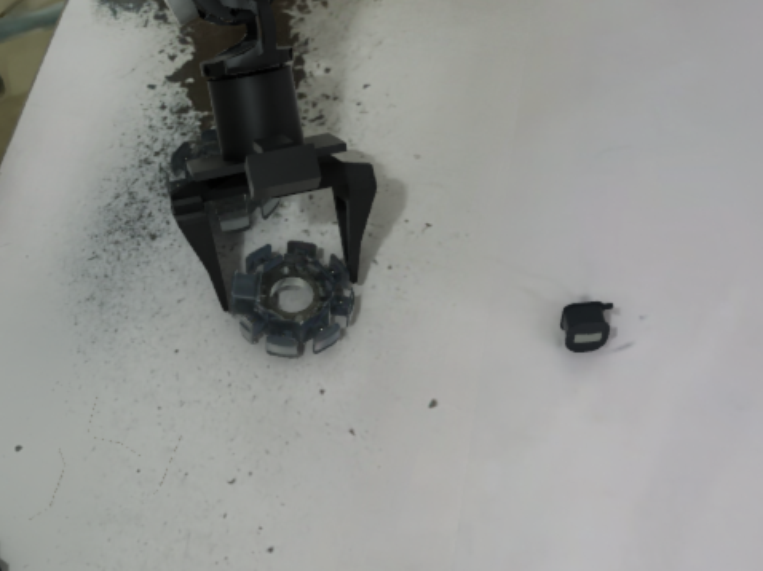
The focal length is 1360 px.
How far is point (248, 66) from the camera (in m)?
0.868
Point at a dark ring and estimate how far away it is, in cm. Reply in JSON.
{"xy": [302, 273], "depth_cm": 94.9}
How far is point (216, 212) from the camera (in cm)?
99.0
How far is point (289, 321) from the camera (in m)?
0.917
